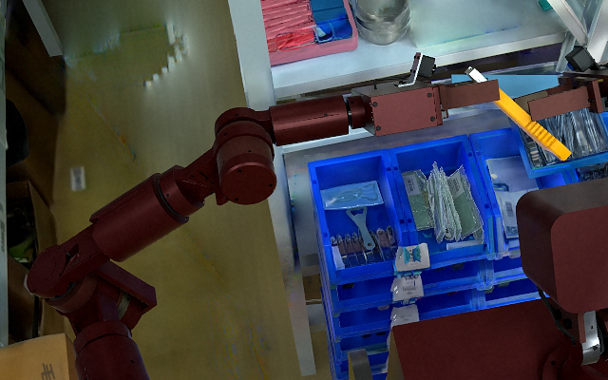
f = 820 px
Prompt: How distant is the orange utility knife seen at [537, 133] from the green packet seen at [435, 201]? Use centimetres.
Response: Looks like 31 cm.

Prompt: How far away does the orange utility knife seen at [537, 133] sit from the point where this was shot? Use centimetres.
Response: Looks like 94 cm.

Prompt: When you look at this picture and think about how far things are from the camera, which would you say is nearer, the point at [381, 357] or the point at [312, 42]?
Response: The point at [312, 42] is in front.

